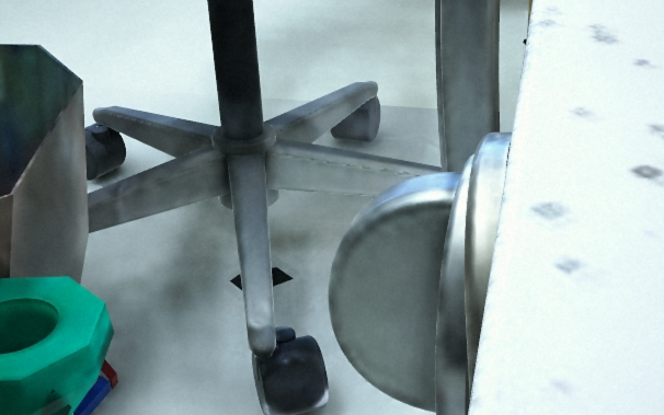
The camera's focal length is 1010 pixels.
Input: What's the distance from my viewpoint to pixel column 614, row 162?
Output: 9.8 cm.
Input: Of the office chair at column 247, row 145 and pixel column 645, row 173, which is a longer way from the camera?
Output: The office chair at column 247, row 145.
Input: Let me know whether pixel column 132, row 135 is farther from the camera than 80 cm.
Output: Yep.
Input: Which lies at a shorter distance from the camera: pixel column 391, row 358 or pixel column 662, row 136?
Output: Pixel column 662, row 136.
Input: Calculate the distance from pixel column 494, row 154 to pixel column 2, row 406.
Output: 57.2 cm.
